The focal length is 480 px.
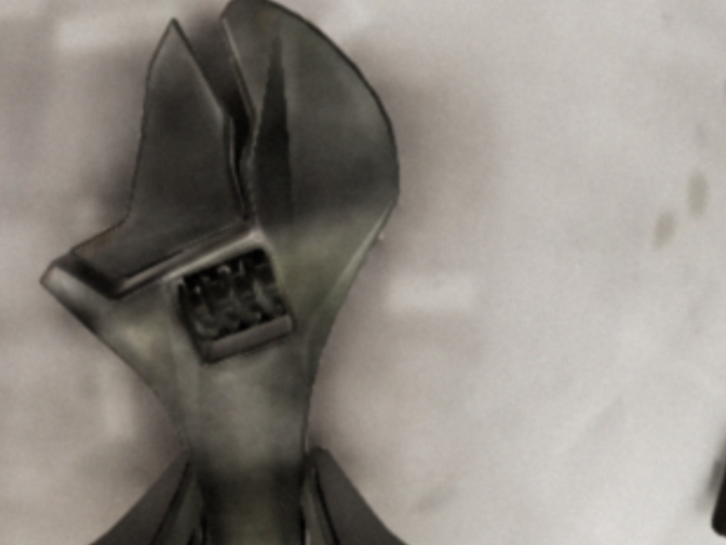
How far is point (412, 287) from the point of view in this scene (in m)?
0.09

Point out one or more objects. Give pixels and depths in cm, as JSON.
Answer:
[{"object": "silver adjustable wrench", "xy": [236, 414], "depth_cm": 7.7}]

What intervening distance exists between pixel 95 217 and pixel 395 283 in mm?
57

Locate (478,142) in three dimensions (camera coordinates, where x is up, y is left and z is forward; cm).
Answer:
(2.5, -2.2, 8.8)

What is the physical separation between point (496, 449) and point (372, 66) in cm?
8.8

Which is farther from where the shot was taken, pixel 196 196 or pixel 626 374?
pixel 626 374

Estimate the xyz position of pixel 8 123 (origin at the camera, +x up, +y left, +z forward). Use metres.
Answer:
(0.029, 0.063, 0.067)

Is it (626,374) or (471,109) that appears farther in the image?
(626,374)

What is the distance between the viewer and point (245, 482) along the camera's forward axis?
0.269 feet

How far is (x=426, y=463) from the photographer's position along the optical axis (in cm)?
10.4

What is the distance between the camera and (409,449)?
4.01 inches

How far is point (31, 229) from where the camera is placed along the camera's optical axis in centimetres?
7.3

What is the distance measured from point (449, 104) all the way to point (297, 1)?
33 mm

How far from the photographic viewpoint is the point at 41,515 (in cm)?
8.7

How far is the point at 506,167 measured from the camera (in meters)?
0.09

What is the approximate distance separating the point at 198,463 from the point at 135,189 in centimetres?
5.0

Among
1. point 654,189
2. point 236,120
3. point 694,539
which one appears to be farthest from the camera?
point 694,539

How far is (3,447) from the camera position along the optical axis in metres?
0.08
